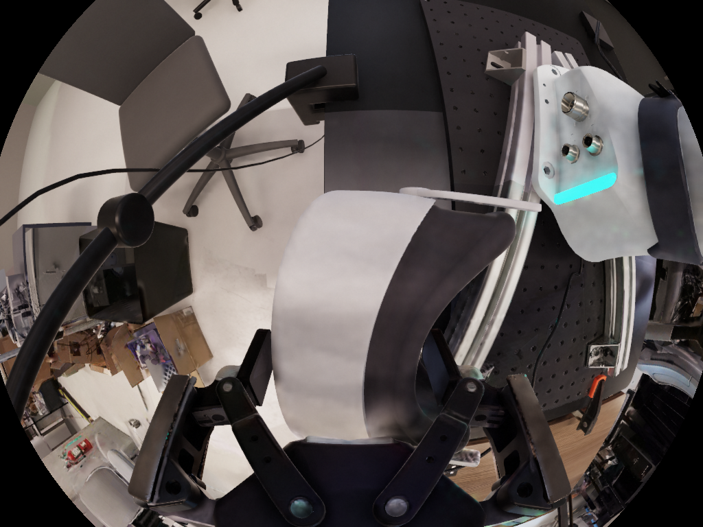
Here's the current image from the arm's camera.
Guess how far the headset located at x=366, y=317 is from the lens. 10 centimeters.
depth check: the point at x=205, y=173 beyond the point at x=594, y=314? (yes/no) Yes.
Estimate the camera's range to the point at x=327, y=330. 10 centimeters.
the point at x=369, y=18 or the point at x=246, y=95 nearer to camera The point at x=369, y=18.
Estimate depth: the point at x=176, y=366. 83 centimeters.
Would you say the point at x=330, y=141 sits under 60 centimeters away from the camera? (yes/no) Yes.
